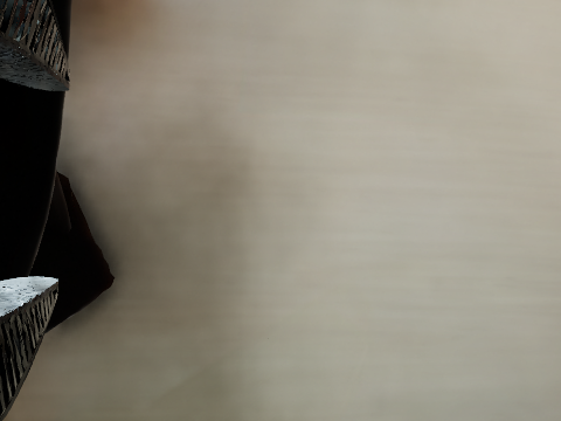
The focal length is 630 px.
Prompt: how far is it the surface at 400,323 to the surface at 304,61
Give it in centimeters. Roughly is fine.
Response: 15

Prompt: Could you estimate how far the surface at 534,69 is from the camera? Give it in centimeters. Roughly is fine.
Response: 36

Prompt: From this vantage point, how far off is the surface at 400,323? Give it in centimeters. Roughly is fine.
Response: 35

